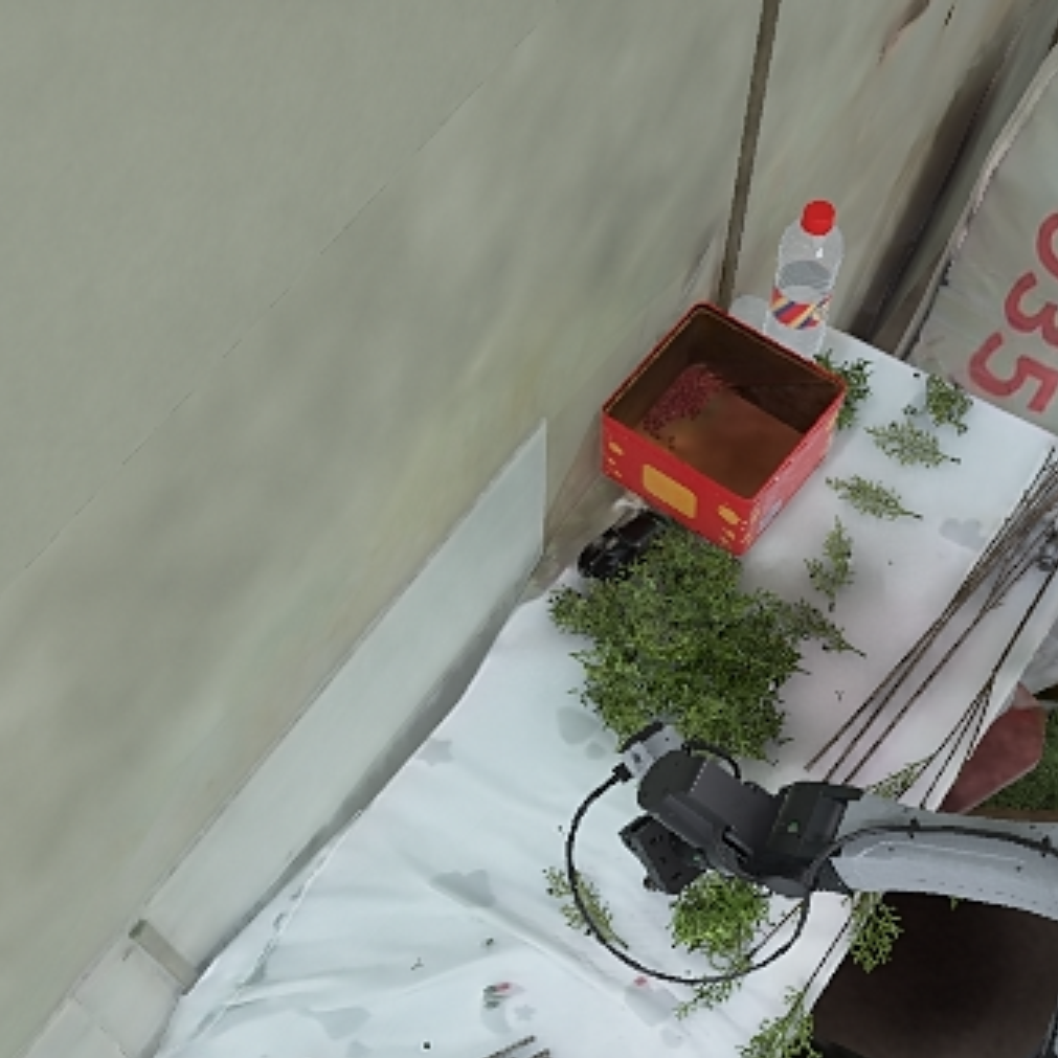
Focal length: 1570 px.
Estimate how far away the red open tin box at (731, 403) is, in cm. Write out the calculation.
True span ≈ 21.3 cm
Edge pixels: (663, 511), (772, 339)
Apparent span = √((772 - 663)² + (511 - 339)²) = 204 px
Distance from the camera = focal length × true span / apparent span = 1570 × 21.3 / 204 = 163.9 cm
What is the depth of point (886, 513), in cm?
168.9
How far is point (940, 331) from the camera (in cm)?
232.5
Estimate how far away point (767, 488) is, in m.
1.592
